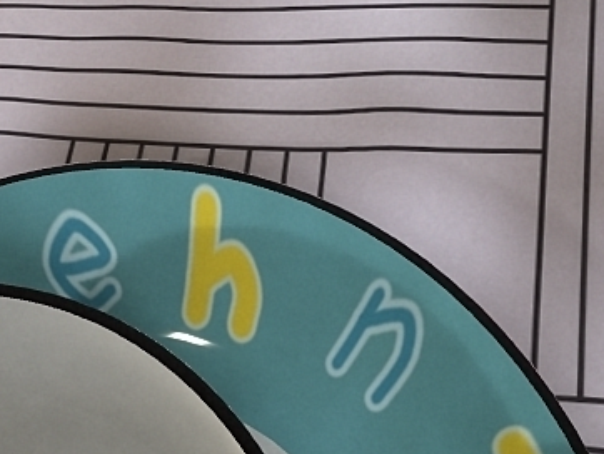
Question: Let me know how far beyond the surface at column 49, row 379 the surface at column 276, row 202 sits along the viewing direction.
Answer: The surface at column 276, row 202 is 0.023 metres farther back.

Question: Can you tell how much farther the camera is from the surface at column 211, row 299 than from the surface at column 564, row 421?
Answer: The surface at column 211, row 299 sits 0.040 metres further back.

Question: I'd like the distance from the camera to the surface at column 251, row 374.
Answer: Around 0.170 metres.

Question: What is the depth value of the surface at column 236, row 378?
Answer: The depth is 0.171 metres.

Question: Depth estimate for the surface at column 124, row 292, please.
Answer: It's about 0.177 metres away.

